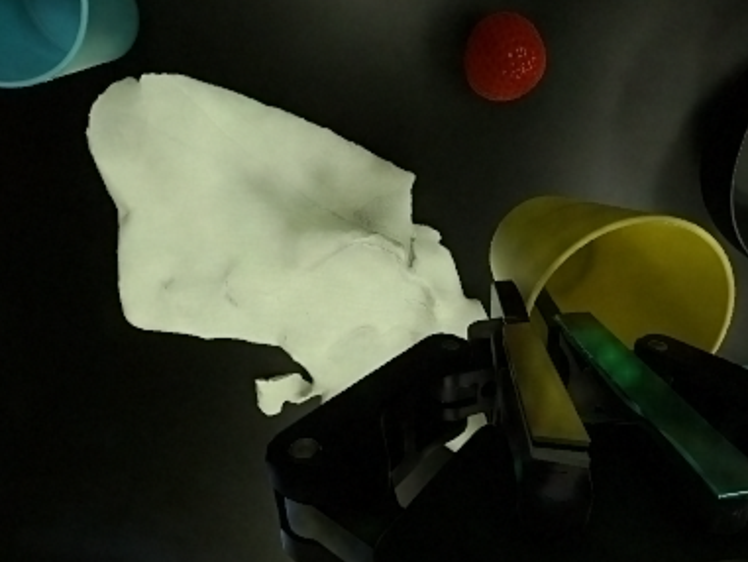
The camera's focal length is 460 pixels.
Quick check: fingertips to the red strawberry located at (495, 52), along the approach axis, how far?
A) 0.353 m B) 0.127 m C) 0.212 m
B) 0.127 m
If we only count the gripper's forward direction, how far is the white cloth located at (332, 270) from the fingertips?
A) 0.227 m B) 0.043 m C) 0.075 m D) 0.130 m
D) 0.130 m
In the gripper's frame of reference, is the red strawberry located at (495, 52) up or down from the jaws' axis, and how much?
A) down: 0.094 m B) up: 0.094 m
B) up: 0.094 m
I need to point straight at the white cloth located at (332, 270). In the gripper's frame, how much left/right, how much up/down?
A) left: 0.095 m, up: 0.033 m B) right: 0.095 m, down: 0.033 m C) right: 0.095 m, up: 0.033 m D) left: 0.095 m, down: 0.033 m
D) left: 0.095 m, down: 0.033 m
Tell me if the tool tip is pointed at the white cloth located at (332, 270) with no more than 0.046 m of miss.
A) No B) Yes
A) No
